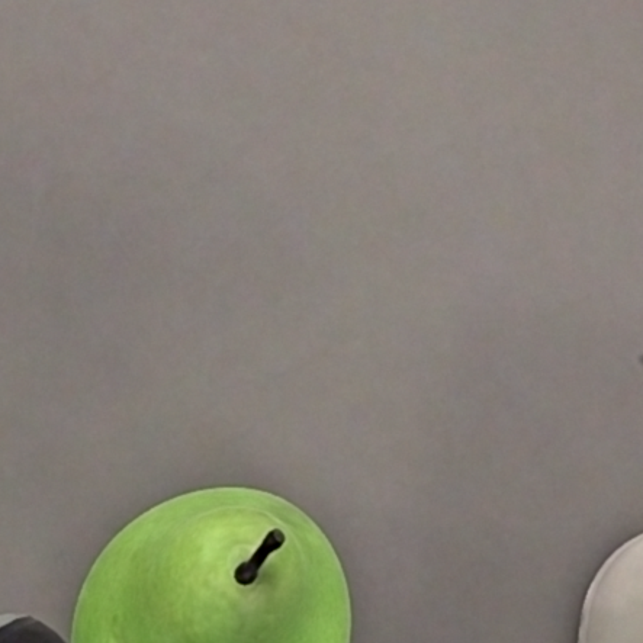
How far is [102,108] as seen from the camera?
0.392 m

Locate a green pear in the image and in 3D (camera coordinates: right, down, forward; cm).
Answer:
(254,579), at (-1.5, 5.5, 22.8)

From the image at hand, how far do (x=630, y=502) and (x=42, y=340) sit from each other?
198 millimetres

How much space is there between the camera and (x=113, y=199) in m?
0.374

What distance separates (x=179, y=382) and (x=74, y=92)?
13.1 cm

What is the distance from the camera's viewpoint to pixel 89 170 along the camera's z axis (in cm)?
37.9

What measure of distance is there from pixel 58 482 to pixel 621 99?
0.253 m

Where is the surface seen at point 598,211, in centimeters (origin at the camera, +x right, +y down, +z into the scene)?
(10.1, -4.1, 37.7)

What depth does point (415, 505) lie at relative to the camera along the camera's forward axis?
0.328 m

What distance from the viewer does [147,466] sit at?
33.1cm

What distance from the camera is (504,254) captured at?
14.49 inches

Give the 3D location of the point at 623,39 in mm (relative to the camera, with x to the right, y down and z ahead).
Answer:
(123, -115, 414)

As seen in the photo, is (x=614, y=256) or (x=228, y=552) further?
(x=614, y=256)

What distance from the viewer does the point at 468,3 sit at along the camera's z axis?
0.420 m

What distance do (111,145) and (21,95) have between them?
0.045 metres

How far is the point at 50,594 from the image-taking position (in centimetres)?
31.3
